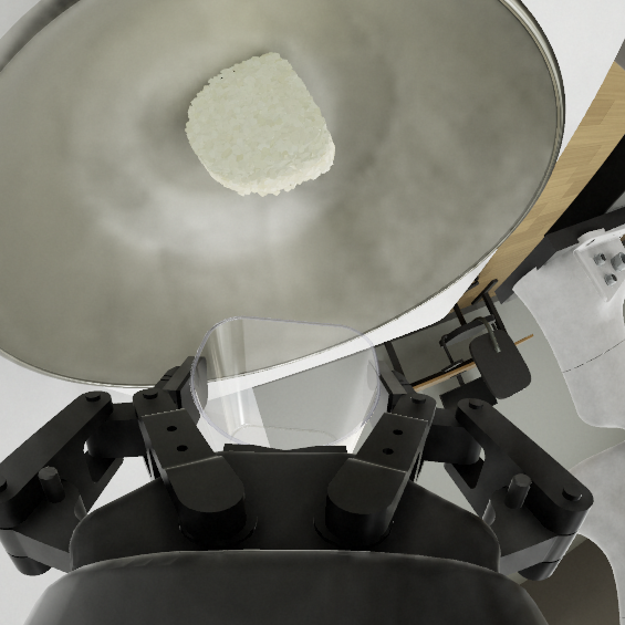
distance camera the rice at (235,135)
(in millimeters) ~115 millimeters
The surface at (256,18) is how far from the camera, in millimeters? ~103 millimeters
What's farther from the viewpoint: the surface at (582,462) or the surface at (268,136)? The surface at (582,462)
